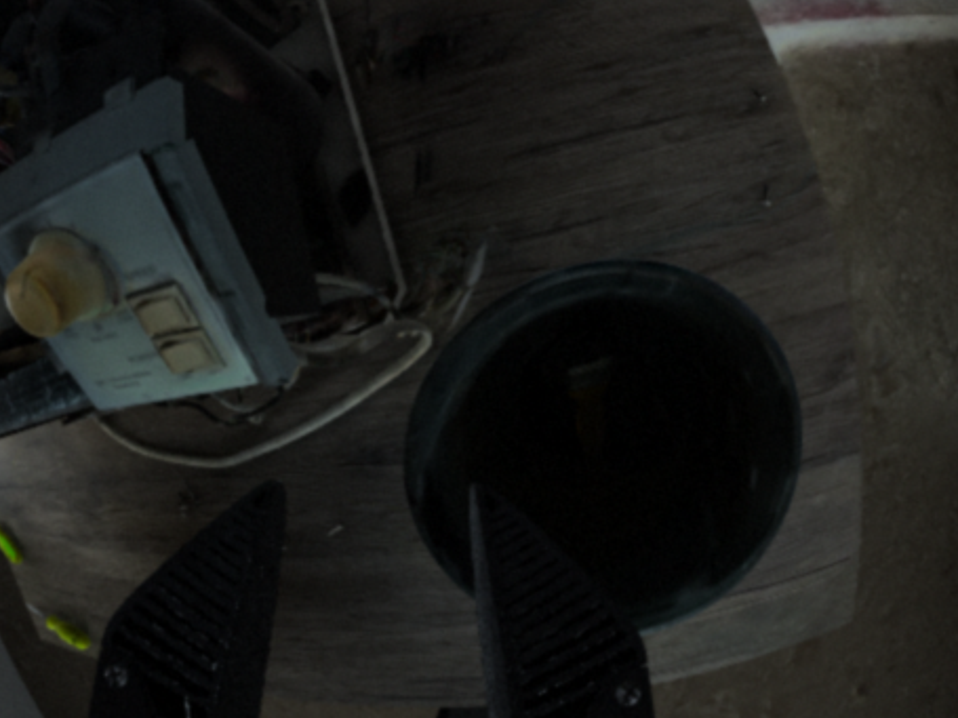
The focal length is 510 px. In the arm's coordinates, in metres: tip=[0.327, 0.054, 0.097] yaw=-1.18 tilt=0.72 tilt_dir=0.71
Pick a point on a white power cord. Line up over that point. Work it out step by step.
White power cord: pixel (415, 352)
Spot straight below the gripper: (466, 387)
Offset right in the image ≈ -0.059 m
Offset up in the image ≈ 0.002 m
Image right, in the arm's axes = (cos(yaw), sin(yaw)) = (cos(-1.18), sin(-1.18)) = (0.381, -0.925)
Image up, in the arm's axes = (-sin(yaw), cos(yaw)) = (0.925, 0.381)
Move = offset right · image right + offset up · image up = -0.059 · (0.381, -0.925) + 0.002 · (0.925, 0.381) = (-0.021, 0.055) m
New position = tip + move = (0.327, 0.054) + (-0.021, 0.055) = (0.306, 0.109) m
Distance to move = √((-0.021)² + 0.055²) = 0.059 m
Lined up already (within 0.02 m)? 0.059 ≥ 0.02, so no
